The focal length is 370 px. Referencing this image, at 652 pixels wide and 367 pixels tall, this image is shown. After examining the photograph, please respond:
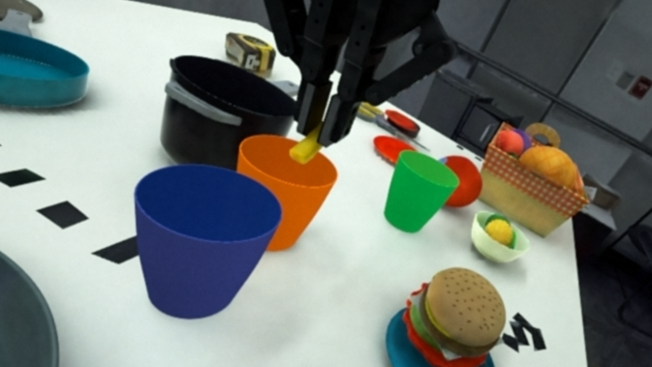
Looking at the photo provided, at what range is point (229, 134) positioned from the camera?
0.374 metres

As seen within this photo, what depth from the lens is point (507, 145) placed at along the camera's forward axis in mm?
618

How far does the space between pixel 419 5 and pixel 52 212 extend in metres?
0.285

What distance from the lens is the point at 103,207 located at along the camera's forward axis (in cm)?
33.8

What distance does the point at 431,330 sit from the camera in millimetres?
260

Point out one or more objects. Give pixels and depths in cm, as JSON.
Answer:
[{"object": "blue cup", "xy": [188, 213], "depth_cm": 29.1}, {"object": "teal frying pan", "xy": [47, 76], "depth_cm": 47.8}, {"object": "basket", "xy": [530, 202], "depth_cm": 53.8}, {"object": "toy hamburger", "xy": [466, 318], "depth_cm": 24.4}]

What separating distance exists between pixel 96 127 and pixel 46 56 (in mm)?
121

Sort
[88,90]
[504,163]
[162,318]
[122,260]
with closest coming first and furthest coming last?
[162,318]
[122,260]
[88,90]
[504,163]

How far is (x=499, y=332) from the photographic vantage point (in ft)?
0.808

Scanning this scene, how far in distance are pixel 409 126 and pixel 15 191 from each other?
1.874 ft

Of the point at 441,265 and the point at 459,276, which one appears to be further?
the point at 441,265

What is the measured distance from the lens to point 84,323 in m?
0.252

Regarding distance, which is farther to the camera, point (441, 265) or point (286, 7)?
point (441, 265)

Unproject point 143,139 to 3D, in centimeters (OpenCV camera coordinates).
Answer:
(-16.1, -3.9, 43.6)

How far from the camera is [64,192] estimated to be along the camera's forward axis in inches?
13.45

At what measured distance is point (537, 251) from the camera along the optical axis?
50.5 centimetres

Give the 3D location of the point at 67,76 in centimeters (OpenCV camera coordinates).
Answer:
(-24.8, -10.8, 49.2)

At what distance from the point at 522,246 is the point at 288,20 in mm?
390
